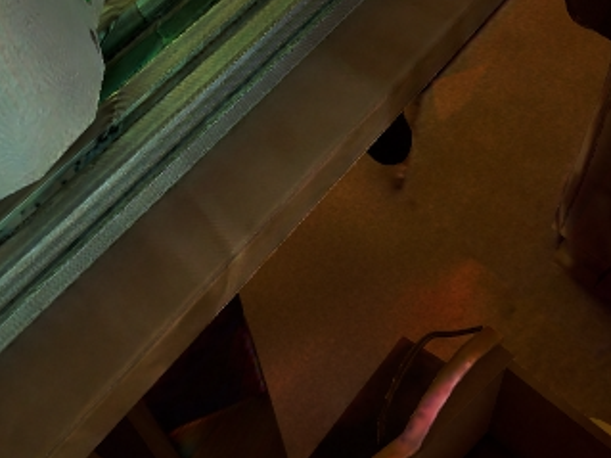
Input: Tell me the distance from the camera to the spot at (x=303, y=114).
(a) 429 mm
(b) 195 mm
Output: a
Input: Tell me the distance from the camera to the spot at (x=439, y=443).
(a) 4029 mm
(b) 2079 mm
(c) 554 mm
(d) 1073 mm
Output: c
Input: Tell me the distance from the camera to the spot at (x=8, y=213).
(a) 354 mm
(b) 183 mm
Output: a
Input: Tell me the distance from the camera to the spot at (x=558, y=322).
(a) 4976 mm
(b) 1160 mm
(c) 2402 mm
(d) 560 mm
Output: b
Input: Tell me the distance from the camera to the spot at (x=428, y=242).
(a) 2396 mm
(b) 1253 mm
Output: b
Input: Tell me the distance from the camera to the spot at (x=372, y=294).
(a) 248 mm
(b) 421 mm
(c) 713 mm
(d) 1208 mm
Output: d
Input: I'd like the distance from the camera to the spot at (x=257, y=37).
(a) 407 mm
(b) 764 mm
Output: a
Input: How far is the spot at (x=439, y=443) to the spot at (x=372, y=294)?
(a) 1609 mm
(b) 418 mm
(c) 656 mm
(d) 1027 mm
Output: c
